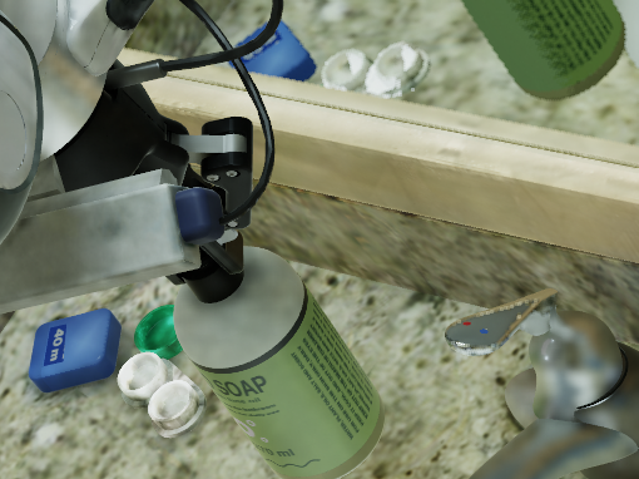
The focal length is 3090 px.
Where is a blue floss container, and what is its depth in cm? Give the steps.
Pixel: (77, 359)
Opposite edges: (30, 361), (120, 339)
Size in the image = √((120 - 30)² + (361 - 339)²) = 93 px
Physical size ≈ 5.3 cm
Depth = focal length · physical size / size in the image = 3090 · 5.3 / 93 = 176.1 cm
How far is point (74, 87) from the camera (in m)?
1.309
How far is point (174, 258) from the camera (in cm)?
128.2
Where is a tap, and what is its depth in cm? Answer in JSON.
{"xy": [581, 347], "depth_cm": 146.4}
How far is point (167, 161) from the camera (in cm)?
138.7
